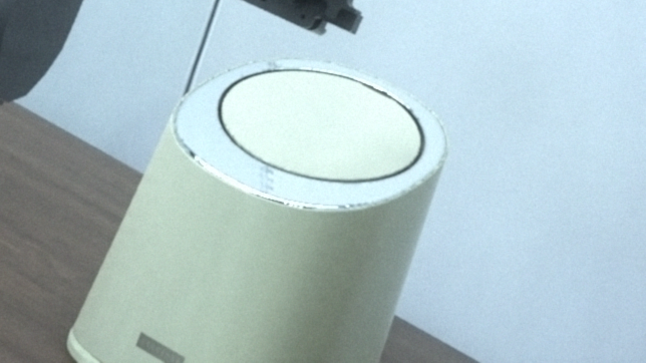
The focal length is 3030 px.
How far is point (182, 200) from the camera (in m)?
1.454
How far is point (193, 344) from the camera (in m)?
1.450
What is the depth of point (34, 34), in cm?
96.1
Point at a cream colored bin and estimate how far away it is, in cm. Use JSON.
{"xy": [330, 296], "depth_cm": 144.7}
